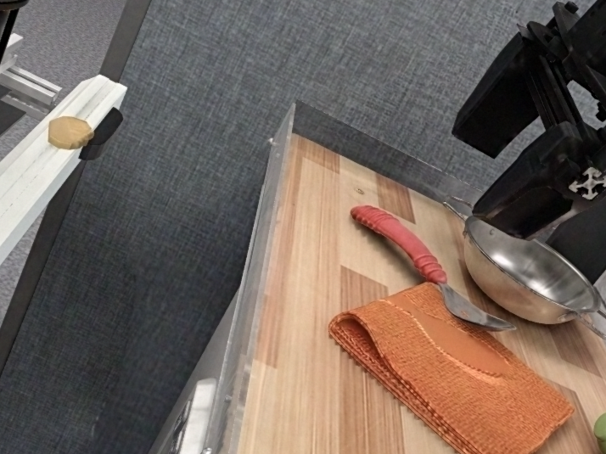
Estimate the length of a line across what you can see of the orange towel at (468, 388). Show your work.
Actual size ≈ 10.3 cm
Edges: (369, 303), (538, 448)
Apparent size = √((538 - 369)² + (448 - 303)²) = 223 px
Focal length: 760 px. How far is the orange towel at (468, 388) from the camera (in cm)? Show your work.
Distance = focal length · actual size / apparent size = 760 · 10.3 / 223 = 35.1 cm
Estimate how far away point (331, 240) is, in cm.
45.8
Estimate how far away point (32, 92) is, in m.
0.484
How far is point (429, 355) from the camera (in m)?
0.378
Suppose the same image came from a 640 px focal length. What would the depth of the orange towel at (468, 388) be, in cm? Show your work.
Distance = focal length · actual size / apparent size = 640 · 10.3 / 223 = 29.6 cm
